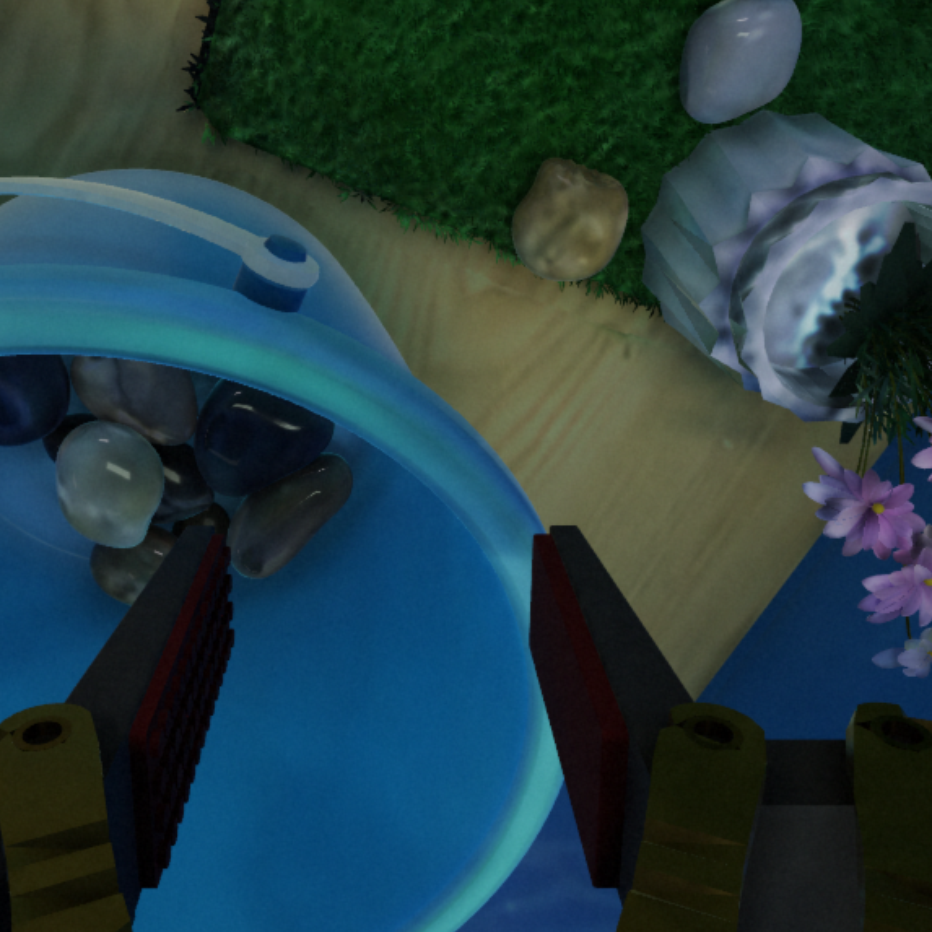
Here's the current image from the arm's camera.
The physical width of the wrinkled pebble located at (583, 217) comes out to 36 mm.
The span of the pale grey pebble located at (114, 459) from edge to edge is 36 mm.
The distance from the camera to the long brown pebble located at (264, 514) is 362 mm.
